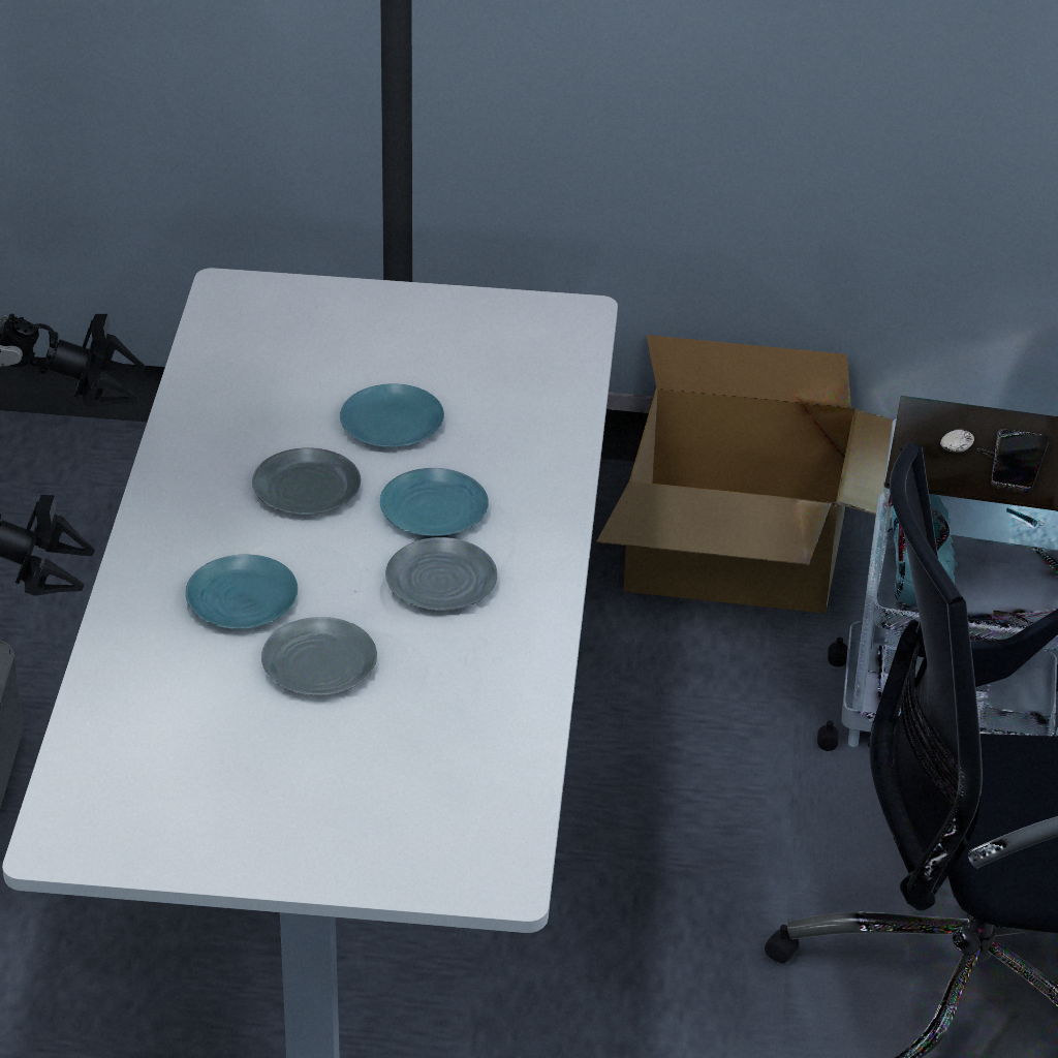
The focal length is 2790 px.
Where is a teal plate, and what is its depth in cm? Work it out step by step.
Position in the image: (228, 600)
Endpoints: (185, 591), (297, 591)
Size in the image = 297 - 185 = 112 px
True size ≈ 18.0 cm
Depth = focal length · true size / size in the image = 2790 · 18.0 / 112 = 448.4 cm
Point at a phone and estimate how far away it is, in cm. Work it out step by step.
Position in the image: (1023, 467)
Endpoints: (994, 457), (1041, 464)
Size in the image = √((1041 - 994)² + (464 - 457)²) = 48 px
True size ≈ 8.5 cm
Depth = focal length · true size / size in the image = 2790 · 8.5 / 48 = 494.1 cm
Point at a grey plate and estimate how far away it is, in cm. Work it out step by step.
Position in the image: (324, 654)
Endpoints: (261, 656), (377, 656)
Size in the image = 377 - 261 = 116 px
True size ≈ 18.2 cm
Depth = focal length · true size / size in the image = 2790 · 18.2 / 116 = 437.7 cm
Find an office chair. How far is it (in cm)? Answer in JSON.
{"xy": [1002, 786], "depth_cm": 467.6}
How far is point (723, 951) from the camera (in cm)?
498.1
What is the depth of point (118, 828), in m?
4.129
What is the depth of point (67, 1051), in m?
4.767
